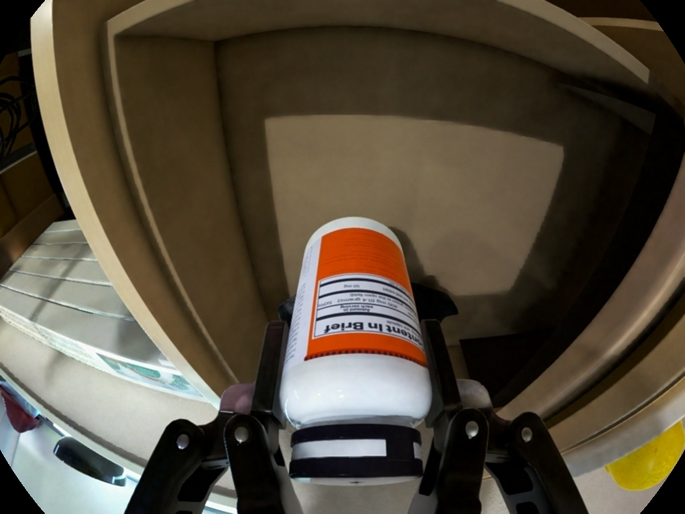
[request] Tell me the distance between the camera and the pill bottle near x=360, y=436.
Options: 5.5 cm | 2.7 cm
[reply] 5.5 cm
[request] Find the distance between pixel x=142, y=307 and the camera.
Options: 6.9 cm | 16.4 cm | 4.5 cm | 10.6 cm
[reply] 10.6 cm
[request] Depth-wise, pixel x=191, y=177 or pixel x=433, y=286: which comes first?
Options: pixel x=433, y=286 | pixel x=191, y=177
[reply] pixel x=191, y=177
[request] Could you estimate how far pixel x=368, y=153 is from the camera?
Options: 30.7 cm | 17.2 cm
[reply] 17.2 cm
[request] Is pixel x=87, y=95 set back farther from the camera than pixel x=77, y=231?
Options: Yes | No
[reply] No
[request] Depth of pixel x=315, y=253 from the viewer?
Options: 2.5 cm | 11.3 cm | 5.3 cm
[reply] 11.3 cm
[request] Between pixel x=77, y=231 and the pill bottle near x=360, y=436, how far is it?
Options: 38.6 cm | 62.4 cm | 100.7 cm
[reply] 100.7 cm
